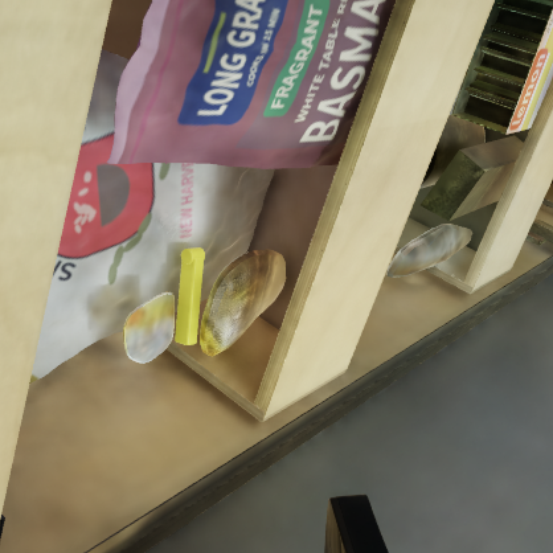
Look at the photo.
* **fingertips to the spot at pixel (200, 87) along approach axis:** 8.8 inches
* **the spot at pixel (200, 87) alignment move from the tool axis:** Right by 1.1 inches, then up by 2.2 inches
